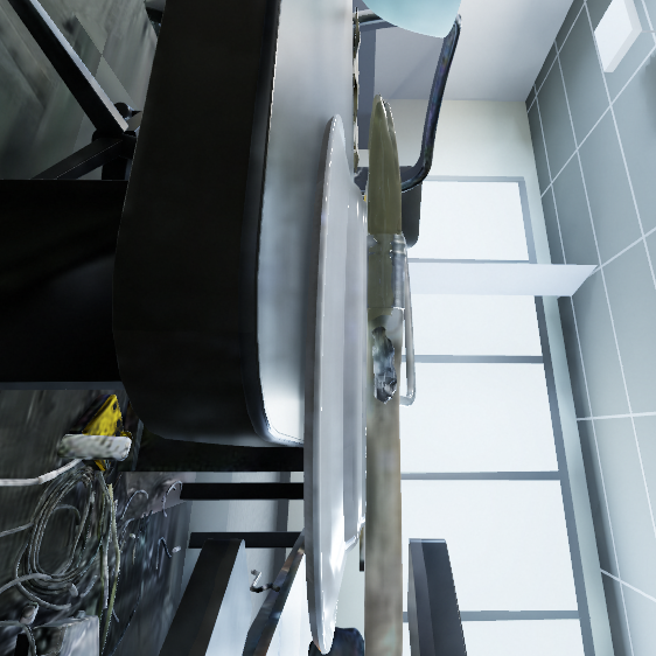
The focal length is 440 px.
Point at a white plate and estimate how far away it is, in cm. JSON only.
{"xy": [341, 255], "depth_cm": 12.0}
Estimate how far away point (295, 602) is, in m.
1.097
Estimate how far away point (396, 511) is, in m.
0.151
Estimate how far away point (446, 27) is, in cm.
28.1
